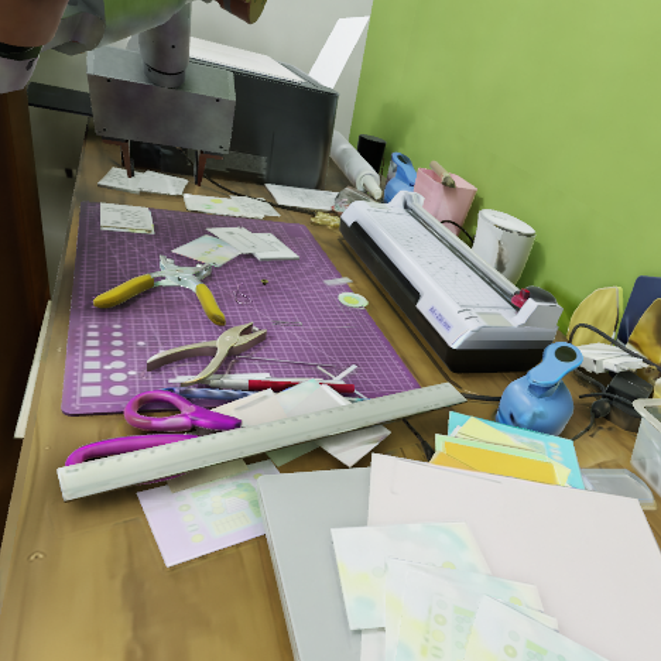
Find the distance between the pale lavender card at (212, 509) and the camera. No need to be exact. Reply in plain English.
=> Looking through the camera, the pale lavender card at (212, 509) is about 14 in away.
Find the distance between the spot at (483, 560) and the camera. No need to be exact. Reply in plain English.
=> Looking through the camera, the spot at (483, 560) is about 13 in away.
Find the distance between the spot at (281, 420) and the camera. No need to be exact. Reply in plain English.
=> Looking through the camera, the spot at (281, 420) is about 17 in away.
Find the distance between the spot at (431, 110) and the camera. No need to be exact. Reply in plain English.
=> Looking through the camera, the spot at (431, 110) is about 43 in away.
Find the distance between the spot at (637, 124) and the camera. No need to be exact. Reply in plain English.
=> Looking through the camera, the spot at (637, 124) is about 24 in away.
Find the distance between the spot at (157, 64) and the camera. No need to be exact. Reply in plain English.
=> Looking through the camera, the spot at (157, 64) is about 24 in away.
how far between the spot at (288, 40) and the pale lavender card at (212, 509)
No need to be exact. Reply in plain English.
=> Measured point to point, the spot at (288, 40) and the pale lavender card at (212, 509) are 51 in apart.
